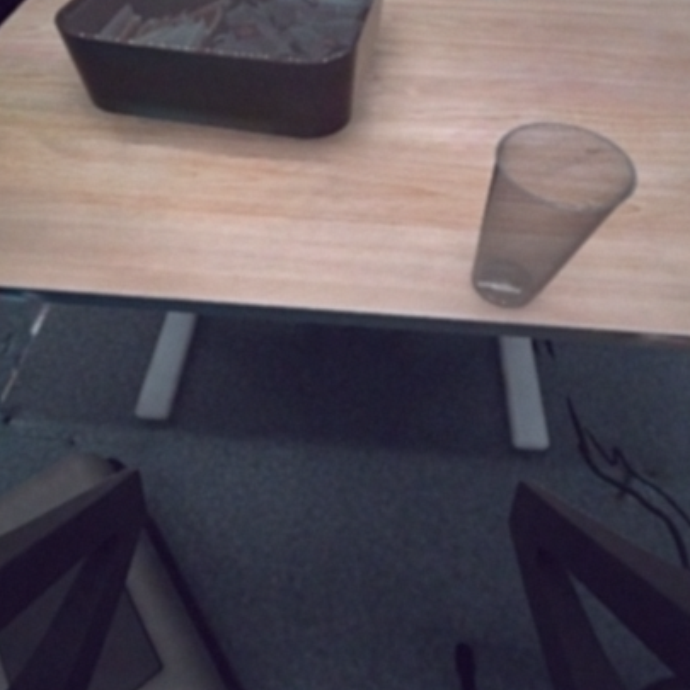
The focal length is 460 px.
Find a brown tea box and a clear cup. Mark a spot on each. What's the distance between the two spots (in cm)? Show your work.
Brown tea box: at (128, 79), depth: about 38.4 cm
Clear cup: at (552, 184), depth: about 28.0 cm
Gap in the image plane: about 32.8 cm
Depth gap = 38.4 - 28.0 = 10.4 cm
Straight-line distance = sqrt(gap in the image plane^2 + depth gap^2) = sqrt(32.8^2 + 10.4^2) = 34.4 cm
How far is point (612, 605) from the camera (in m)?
0.074
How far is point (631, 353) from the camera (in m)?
1.015
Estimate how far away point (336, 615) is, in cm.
74.2
